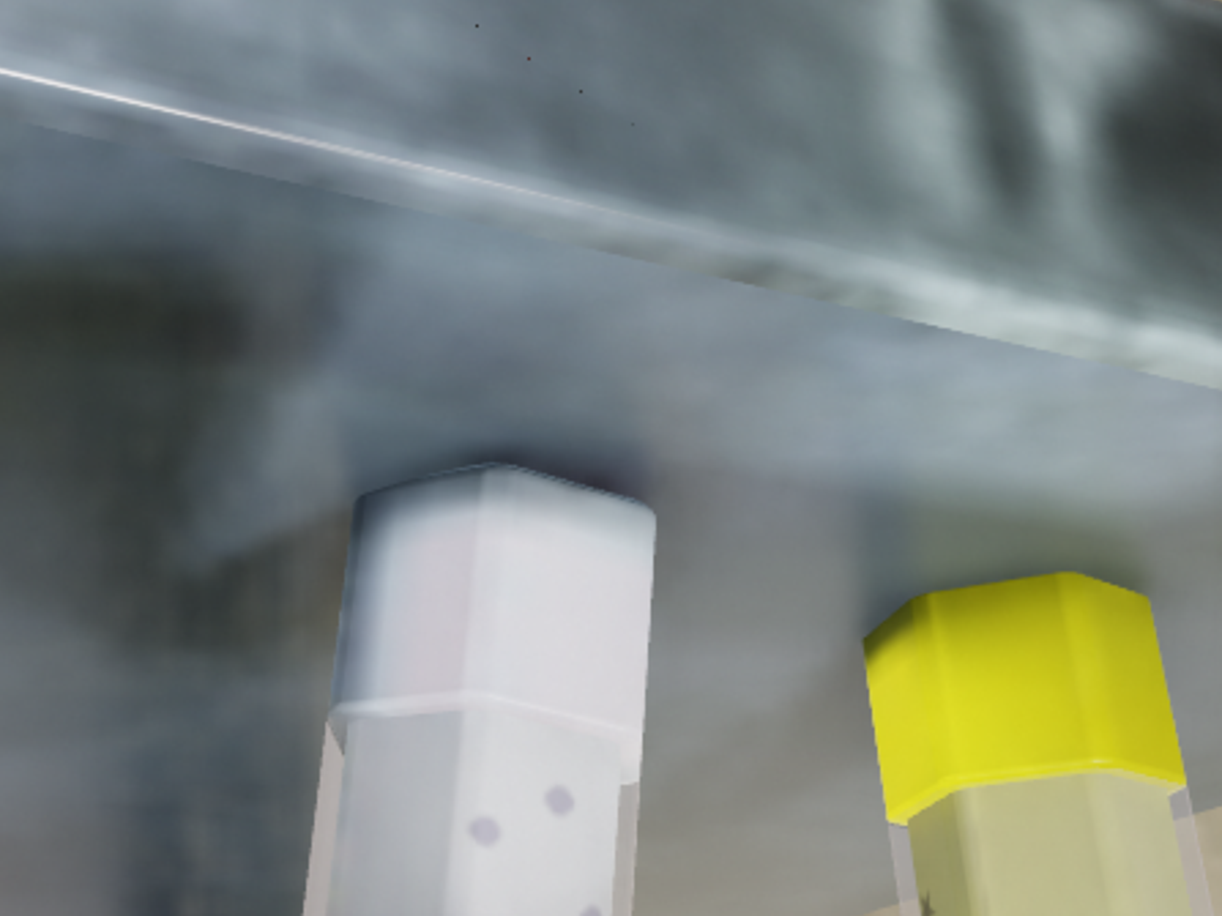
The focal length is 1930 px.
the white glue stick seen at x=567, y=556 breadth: 2.0 cm
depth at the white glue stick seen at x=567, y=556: 12.6 cm
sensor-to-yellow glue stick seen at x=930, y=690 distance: 15.3 cm
